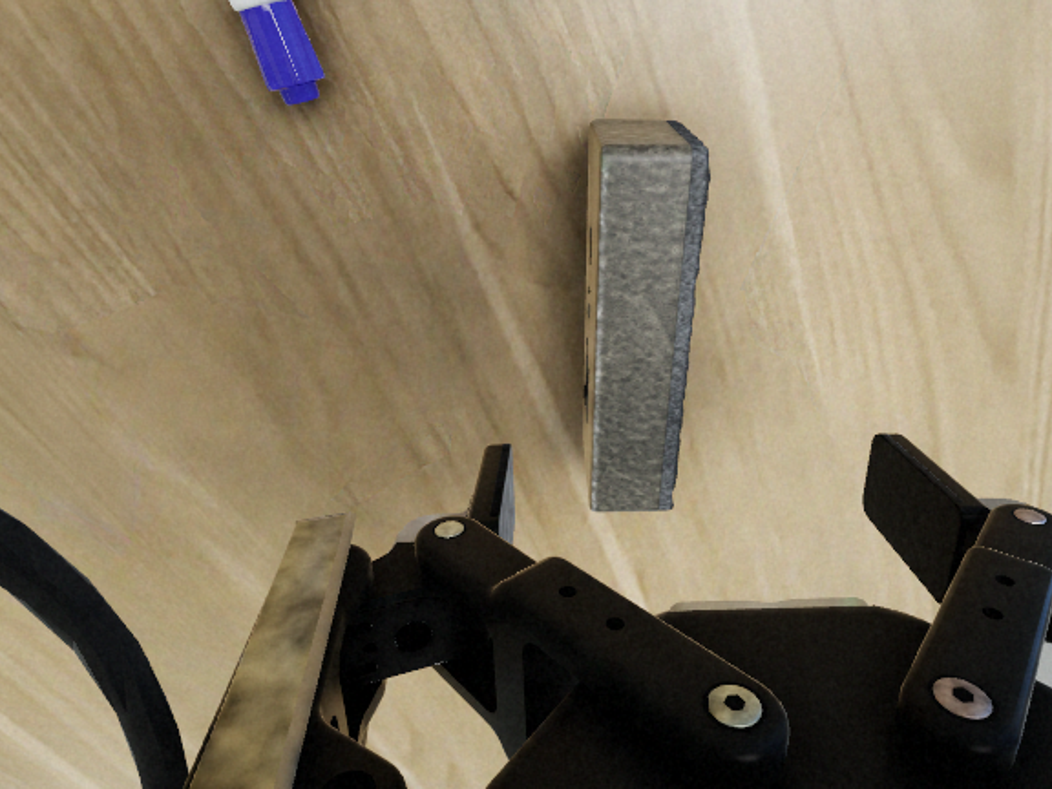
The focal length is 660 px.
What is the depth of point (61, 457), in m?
0.271
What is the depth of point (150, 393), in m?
0.258
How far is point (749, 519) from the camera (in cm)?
30.7
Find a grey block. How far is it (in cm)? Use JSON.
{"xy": [634, 218], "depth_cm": 18.2}
